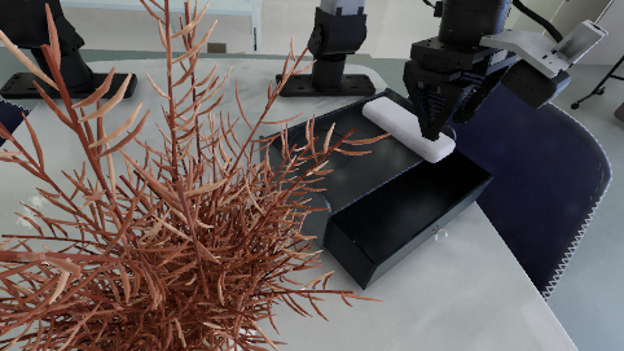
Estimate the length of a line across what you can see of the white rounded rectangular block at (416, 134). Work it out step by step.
True size ≈ 13.4 cm
Edges: (368, 102), (447, 155)
Size in pixels = sqrt((447 - 368)^2 + (155 - 102)^2) = 95 px
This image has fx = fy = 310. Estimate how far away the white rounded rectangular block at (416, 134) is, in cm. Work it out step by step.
Distance from the camera = focal length * true size / size in pixels = 310 * 13.4 / 95 = 43.7 cm
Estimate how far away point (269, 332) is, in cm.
31.0
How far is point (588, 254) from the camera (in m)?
1.317
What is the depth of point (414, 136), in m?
0.404
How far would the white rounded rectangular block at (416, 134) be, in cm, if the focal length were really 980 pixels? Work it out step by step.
Distance from the camera = focal length * true size / size in pixels = 980 * 13.4 / 95 = 138.2 cm
